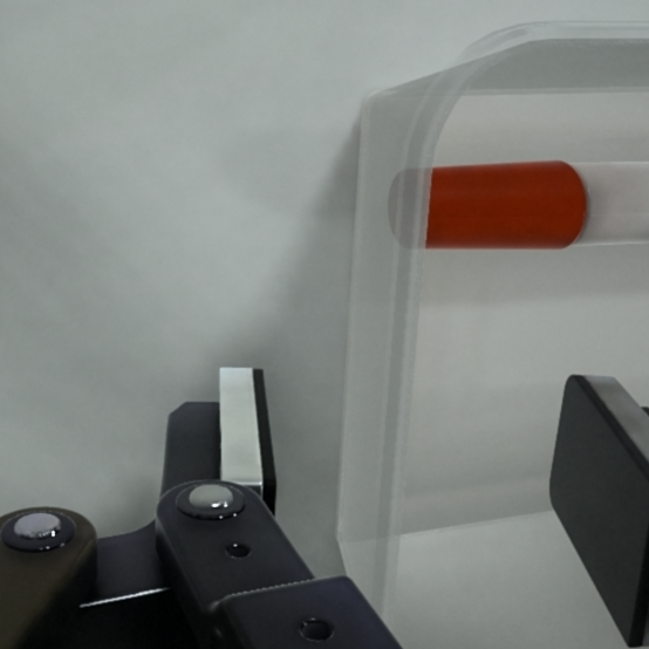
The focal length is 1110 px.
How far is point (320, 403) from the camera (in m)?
0.21
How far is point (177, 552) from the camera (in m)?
0.11
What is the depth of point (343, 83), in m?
0.19
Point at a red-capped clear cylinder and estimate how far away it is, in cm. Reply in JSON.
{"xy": [552, 213], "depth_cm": 18.7}
